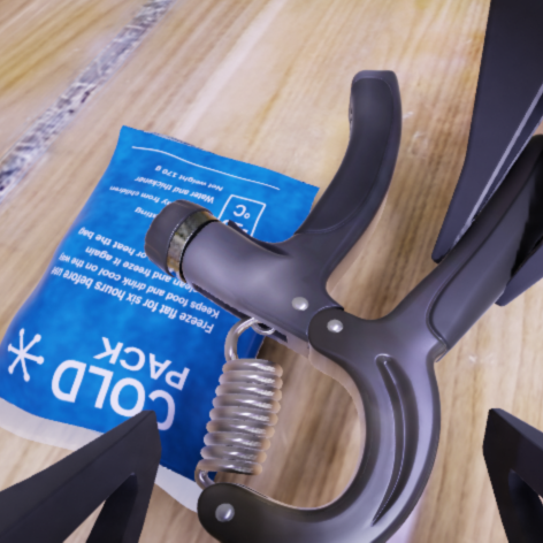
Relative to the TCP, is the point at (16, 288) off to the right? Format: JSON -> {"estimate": false}
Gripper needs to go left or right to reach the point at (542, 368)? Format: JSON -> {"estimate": "right"}
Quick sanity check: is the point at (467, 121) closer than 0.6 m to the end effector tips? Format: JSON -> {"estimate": true}
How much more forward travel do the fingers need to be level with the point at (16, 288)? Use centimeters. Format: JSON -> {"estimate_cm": 12.1}
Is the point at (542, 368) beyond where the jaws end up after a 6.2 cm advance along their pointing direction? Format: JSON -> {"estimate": true}
